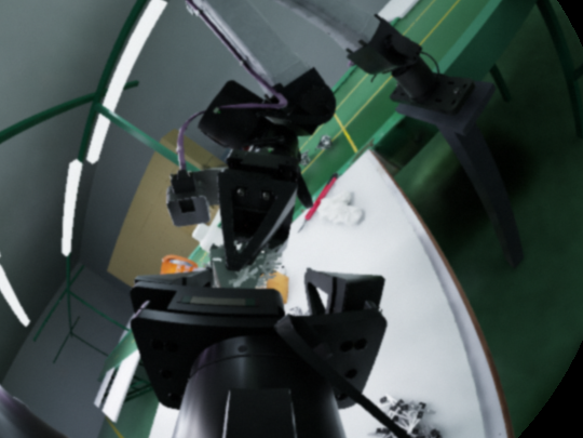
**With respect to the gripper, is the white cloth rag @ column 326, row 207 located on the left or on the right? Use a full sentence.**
Relative to the gripper, the white cloth rag @ column 326, row 207 is on the right.

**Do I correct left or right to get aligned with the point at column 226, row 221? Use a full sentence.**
With respect to the fingers, the point at column 226, row 221 is located on the left.

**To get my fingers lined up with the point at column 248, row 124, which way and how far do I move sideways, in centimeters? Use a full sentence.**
The lateral shift required before the jaws line up with the point at column 248, row 124 is 1.1 centimeters left.

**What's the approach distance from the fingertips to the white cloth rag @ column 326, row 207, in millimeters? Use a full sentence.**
The along-axis distance from the fingertips to the white cloth rag @ column 326, row 207 works out to 284 millimeters.

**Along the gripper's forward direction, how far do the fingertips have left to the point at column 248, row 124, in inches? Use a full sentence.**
Depth-wise, along the approach, the point at column 248, row 124 lies in front of the fingers by 4.3 inches.

